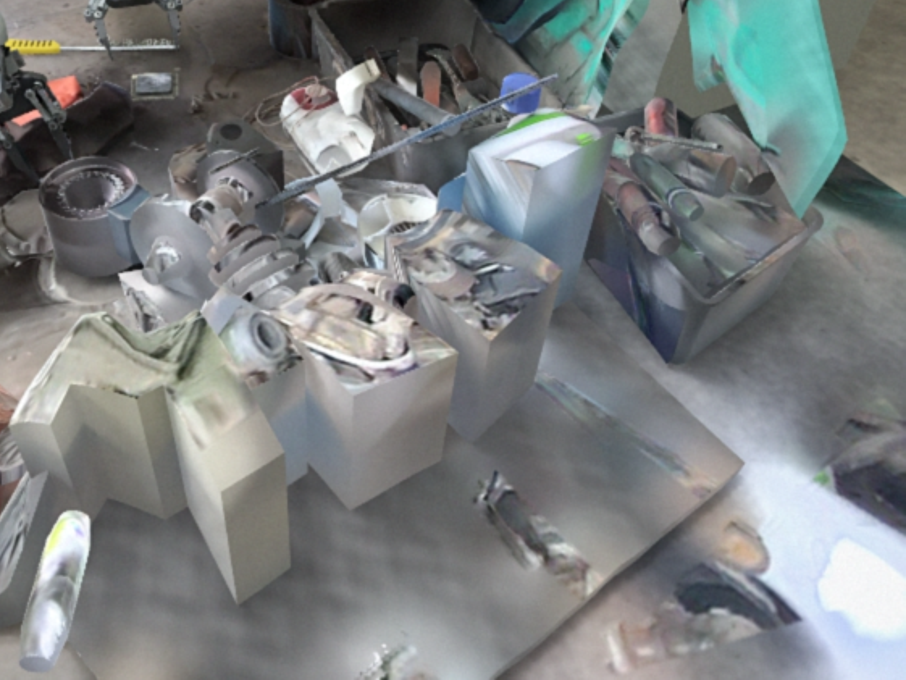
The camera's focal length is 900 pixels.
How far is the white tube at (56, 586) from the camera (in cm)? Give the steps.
Real size ≈ 11.3 cm
Edge pixels: (33, 671), (78, 512)
Size in pixels = √((78 − 33)² + (671 − 512)²) = 165 px
Depth = focal length × real size / size in pixels = 900 × 11.3 / 165 = 61.6 cm
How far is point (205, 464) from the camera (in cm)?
62.6
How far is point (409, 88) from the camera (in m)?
1.253
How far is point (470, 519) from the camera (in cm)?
79.6
